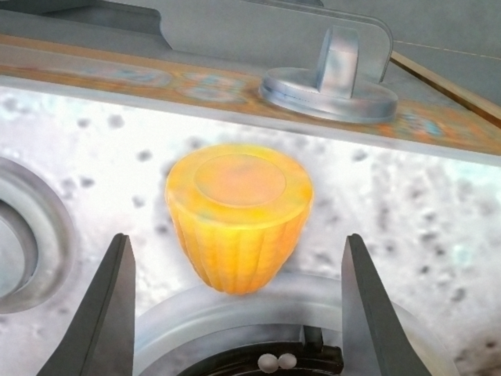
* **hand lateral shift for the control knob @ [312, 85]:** right by 2.5 centimetres
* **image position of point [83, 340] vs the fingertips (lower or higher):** lower
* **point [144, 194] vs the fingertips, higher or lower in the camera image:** higher
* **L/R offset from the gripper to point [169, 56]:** left by 3.6 centimetres
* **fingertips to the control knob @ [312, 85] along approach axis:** 8.1 centimetres
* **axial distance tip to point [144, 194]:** 3.1 centimetres
